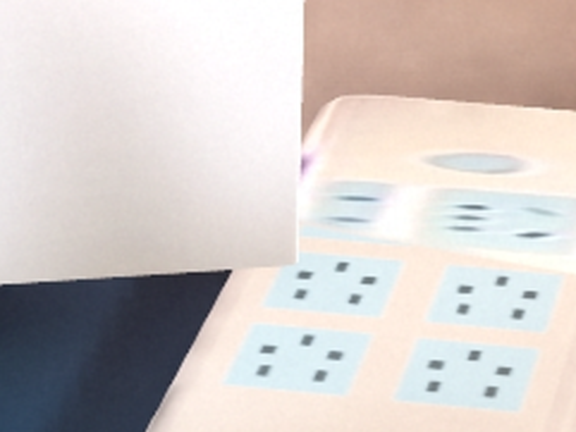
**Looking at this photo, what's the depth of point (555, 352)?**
0.763 m

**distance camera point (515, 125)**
0.880 m

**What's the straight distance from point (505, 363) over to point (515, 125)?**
0.131 m

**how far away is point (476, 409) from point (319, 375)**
0.030 m

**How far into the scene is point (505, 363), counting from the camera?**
0.757 m

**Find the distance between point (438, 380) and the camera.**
0.749 m

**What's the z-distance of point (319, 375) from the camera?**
0.749 m

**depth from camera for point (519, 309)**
0.782 m

